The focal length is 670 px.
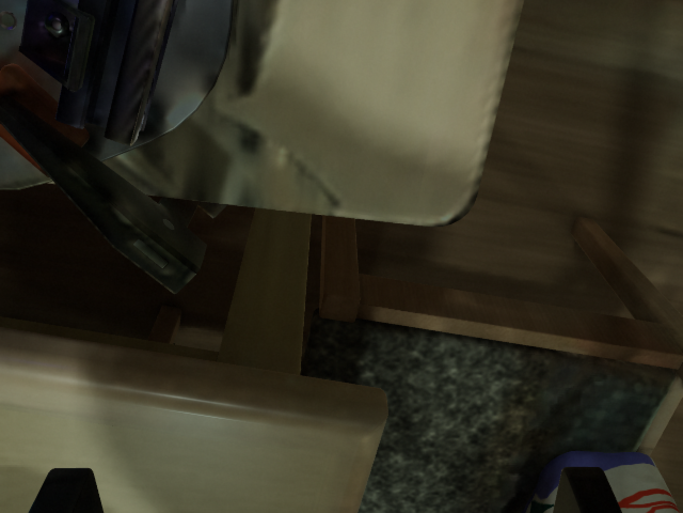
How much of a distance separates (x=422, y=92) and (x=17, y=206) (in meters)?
1.01

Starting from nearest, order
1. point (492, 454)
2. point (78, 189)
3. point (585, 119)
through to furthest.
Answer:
point (78, 189) < point (492, 454) < point (585, 119)

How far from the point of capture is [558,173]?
110.3cm

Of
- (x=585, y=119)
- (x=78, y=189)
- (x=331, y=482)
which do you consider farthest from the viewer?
(x=585, y=119)

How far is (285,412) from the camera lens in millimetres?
351

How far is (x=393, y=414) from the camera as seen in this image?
78.6 cm

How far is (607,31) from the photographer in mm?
999

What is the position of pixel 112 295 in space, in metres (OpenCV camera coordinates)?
(-0.410, 0.070, 1.204)

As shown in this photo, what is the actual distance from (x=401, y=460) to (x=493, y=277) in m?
0.47

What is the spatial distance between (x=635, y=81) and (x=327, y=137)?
0.90 metres

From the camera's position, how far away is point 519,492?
0.85 m

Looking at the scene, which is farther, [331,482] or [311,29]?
[331,482]

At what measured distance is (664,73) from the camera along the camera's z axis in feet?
3.37

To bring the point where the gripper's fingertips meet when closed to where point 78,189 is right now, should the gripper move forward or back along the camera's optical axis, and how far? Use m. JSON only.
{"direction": "forward", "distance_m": 0.124}

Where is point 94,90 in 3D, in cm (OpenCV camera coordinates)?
(-9.6, -6.4, 26.0)

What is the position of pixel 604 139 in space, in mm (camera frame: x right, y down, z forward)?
(421, -187, 1077)

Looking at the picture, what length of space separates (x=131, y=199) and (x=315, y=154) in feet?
0.27

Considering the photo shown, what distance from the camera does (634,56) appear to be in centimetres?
101.6

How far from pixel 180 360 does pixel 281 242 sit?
0.805 ft

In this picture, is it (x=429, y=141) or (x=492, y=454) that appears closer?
(x=429, y=141)

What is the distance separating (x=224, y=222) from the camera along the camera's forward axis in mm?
1139

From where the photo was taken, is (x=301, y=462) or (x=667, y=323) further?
(x=667, y=323)

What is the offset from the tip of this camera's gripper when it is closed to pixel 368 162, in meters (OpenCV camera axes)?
(0.015, -0.083, 0.162)

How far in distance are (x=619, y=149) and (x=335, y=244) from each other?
21.62 inches

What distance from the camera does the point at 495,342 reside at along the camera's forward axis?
2.467ft

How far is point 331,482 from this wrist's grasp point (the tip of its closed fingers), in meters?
0.25

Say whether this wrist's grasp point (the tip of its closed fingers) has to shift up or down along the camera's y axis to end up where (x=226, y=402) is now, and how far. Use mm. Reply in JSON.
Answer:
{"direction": "down", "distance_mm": 35}
